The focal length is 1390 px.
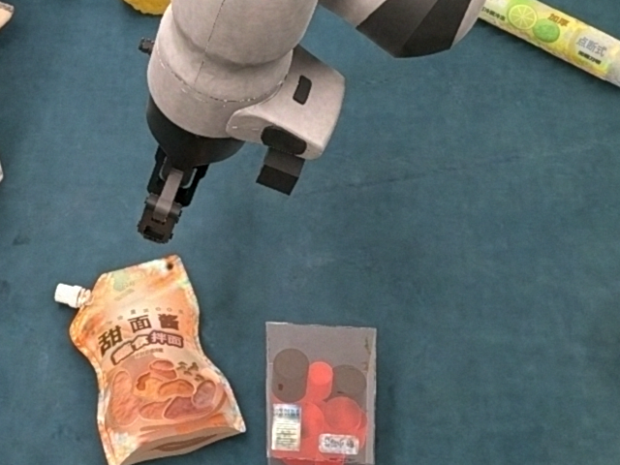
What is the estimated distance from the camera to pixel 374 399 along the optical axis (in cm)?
103.7

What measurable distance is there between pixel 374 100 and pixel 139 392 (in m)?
0.375

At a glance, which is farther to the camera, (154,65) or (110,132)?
(110,132)

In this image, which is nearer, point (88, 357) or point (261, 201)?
point (88, 357)

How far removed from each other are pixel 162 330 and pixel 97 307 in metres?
0.064

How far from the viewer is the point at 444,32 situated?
87.4 cm

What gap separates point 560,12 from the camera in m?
1.309

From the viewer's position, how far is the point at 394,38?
0.878 metres

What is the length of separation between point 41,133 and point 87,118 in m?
0.044

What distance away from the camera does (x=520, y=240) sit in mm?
1212

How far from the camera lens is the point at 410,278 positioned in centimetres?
118.6

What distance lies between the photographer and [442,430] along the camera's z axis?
111.3 centimetres

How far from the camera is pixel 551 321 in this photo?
1.171 meters

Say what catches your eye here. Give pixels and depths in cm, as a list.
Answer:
- clear box [338, 395]: 103.8 cm
- orange spouted pouch [159, 323]: 111.6 cm

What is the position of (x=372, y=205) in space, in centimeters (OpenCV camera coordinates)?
(5.5, -2.3, 122.4)

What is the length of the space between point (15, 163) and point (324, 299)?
30.4 centimetres

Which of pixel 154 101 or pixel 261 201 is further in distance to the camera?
pixel 261 201

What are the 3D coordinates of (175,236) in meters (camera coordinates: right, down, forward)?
(-0.116, 0.004, 1.197)
